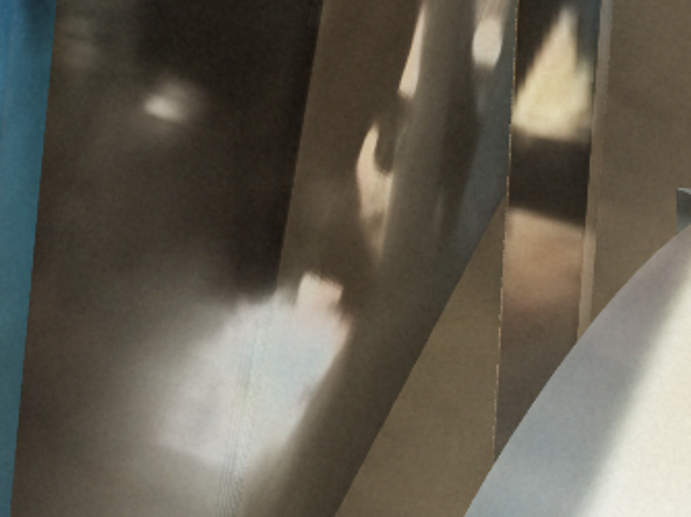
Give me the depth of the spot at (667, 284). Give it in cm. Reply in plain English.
Depth: 30 cm.
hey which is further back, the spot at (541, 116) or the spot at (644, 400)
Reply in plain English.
Probably the spot at (541, 116).
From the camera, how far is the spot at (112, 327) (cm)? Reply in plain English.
About 130 cm.
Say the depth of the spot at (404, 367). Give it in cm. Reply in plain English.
The depth is 176 cm.
